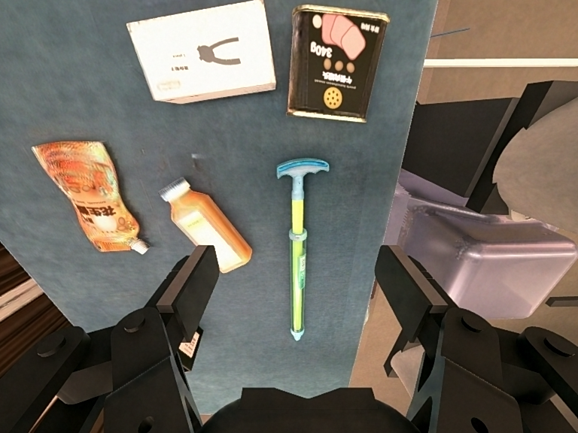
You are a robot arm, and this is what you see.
The distance between the lens and the white box @ (177,42) is 18 cm.
The direct distance between the orange bottle @ (187,216) and the white box @ (177,42) works out to 20 cm.
Comparing how far the orange bottle @ (187,216) and the spot at pixel (238,212) are from the camera, the nearer is the orange bottle @ (187,216).
